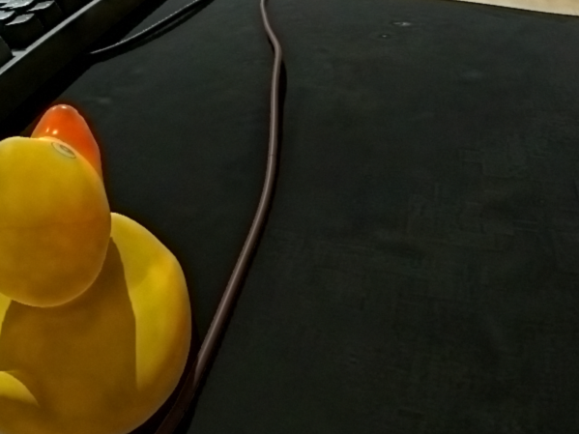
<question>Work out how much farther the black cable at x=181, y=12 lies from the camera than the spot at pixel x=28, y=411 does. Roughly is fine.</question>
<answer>21 centimeters</answer>
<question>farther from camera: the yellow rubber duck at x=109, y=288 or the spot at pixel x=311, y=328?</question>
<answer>The spot at pixel x=311, y=328</answer>
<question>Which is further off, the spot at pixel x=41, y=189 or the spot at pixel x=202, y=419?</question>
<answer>The spot at pixel x=202, y=419</answer>
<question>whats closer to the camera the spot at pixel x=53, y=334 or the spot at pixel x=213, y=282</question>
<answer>The spot at pixel x=53, y=334</answer>
